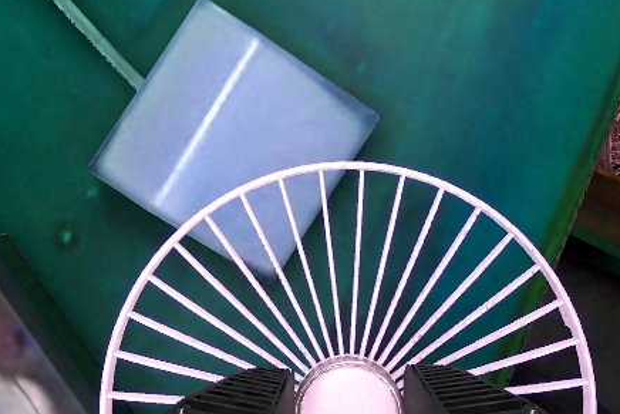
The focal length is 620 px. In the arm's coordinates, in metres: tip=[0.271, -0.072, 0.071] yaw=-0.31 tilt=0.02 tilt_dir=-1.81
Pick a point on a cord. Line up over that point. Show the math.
Cord: pixel (86, 27)
Going straight down, the gripper lands at: (341, 330)
Error right in the picture ~ -0.105 m
Error up in the picture ~ 0.124 m
Picture right, in the arm's axes = (cos(yaw), sin(yaw)) = (cos(-0.31), sin(-0.31)) = (0.952, -0.305)
Picture up, in the arm's axes = (-sin(yaw), cos(yaw)) = (0.305, 0.952)
Move = error right * picture right + error up * picture up = -0.105 * (0.952, -0.305) + 0.124 * (0.305, 0.952) = (-0.062, 0.150) m
Target = tip + move = (0.271, -0.072) + (-0.062, 0.150) = (0.209, 0.078) m
Distance to move = sqrt((-0.062)**2 + 0.150**2) = 0.162 m
Already lined up (within 0.02 m)? 0.162 >= 0.02, so no
